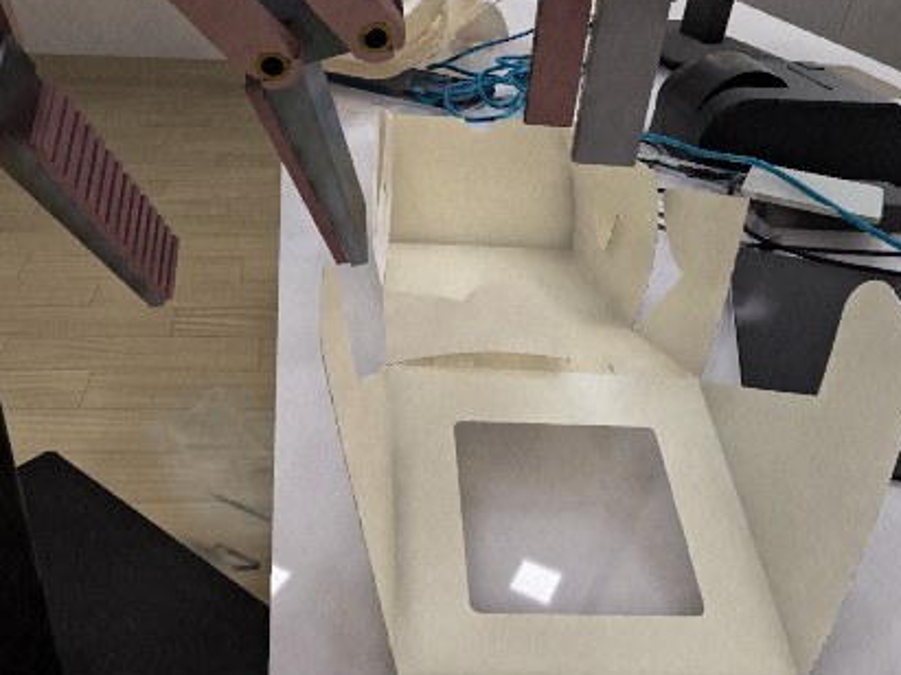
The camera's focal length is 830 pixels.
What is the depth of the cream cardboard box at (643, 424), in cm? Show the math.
Actual size ≈ 17.6 cm
Endpoints: (331, 400), (900, 445)
Apparent size = √((900 − 331)² + (445 − 400)²) = 571 px
Depth = focal length × actual size / apparent size = 830 × 17.6 / 571 = 25.6 cm
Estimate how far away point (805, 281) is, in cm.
50.0
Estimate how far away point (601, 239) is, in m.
0.465
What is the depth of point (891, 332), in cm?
26.1
